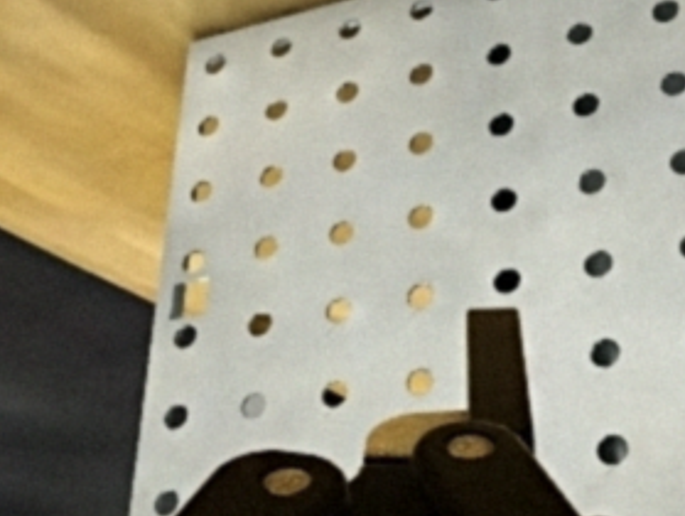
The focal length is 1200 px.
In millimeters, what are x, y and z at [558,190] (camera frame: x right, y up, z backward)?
(59, 19, -328)

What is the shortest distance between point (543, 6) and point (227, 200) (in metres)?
0.115

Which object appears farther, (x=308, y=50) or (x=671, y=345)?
(x=308, y=50)

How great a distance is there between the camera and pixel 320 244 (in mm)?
356

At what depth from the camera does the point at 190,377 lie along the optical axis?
35.5 centimetres

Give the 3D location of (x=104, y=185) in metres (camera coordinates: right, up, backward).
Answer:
(-0.100, 0.031, -0.511)

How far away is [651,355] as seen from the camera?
0.295m

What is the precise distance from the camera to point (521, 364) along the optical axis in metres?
0.148

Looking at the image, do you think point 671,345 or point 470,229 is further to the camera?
point 470,229

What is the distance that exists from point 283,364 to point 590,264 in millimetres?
122

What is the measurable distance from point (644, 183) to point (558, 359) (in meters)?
0.054

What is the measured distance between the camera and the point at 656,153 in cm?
31.9

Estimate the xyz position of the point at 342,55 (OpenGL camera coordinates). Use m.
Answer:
(0.000, 0.065, -0.387)

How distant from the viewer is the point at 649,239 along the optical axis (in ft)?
1.014

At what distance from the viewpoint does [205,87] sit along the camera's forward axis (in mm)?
407

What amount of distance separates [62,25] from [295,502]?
0.336 m

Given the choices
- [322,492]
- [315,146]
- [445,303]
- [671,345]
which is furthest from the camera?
[315,146]

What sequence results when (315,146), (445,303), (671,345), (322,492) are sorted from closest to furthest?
(322,492), (671,345), (445,303), (315,146)

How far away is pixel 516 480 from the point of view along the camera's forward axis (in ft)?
0.376

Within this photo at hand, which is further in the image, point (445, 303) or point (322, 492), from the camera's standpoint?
point (445, 303)

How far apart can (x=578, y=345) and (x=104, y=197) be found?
273 mm

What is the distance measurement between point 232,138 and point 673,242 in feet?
0.498

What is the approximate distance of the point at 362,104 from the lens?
1.226 ft
